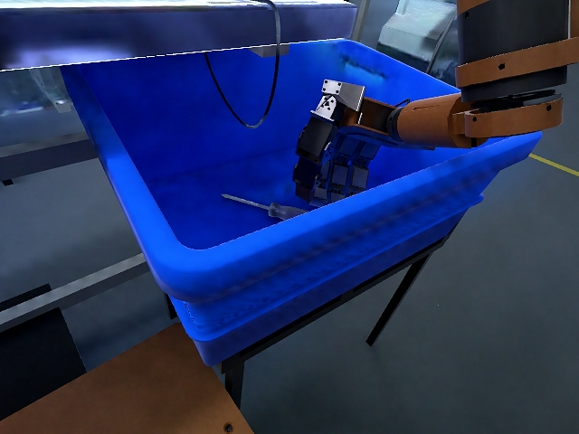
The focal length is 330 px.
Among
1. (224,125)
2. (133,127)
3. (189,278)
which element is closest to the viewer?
(189,278)

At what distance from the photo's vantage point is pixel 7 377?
0.620m

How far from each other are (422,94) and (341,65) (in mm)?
195

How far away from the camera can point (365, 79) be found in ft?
2.130

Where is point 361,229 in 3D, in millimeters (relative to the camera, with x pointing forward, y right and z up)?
(291, 63, -11)

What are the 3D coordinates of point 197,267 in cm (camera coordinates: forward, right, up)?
(20.4, -5.7, -3.1)

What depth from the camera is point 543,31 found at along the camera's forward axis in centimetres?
21.0

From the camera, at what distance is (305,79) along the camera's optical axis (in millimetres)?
645

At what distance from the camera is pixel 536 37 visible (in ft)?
0.691

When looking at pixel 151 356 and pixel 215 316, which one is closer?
pixel 215 316

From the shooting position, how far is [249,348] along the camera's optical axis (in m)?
0.413

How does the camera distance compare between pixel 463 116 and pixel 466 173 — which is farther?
pixel 466 173

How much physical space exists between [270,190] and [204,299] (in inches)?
15.94

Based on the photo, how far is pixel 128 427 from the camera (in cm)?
39.1

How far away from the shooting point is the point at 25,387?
0.620 m

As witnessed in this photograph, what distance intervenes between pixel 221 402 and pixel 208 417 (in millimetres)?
21

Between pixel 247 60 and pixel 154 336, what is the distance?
1.507ft

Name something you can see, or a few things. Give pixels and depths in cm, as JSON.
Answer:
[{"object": "screwdriver", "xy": [282, 212], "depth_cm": 54.6}, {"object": "dark cord", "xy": [278, 36], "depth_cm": 34.4}]
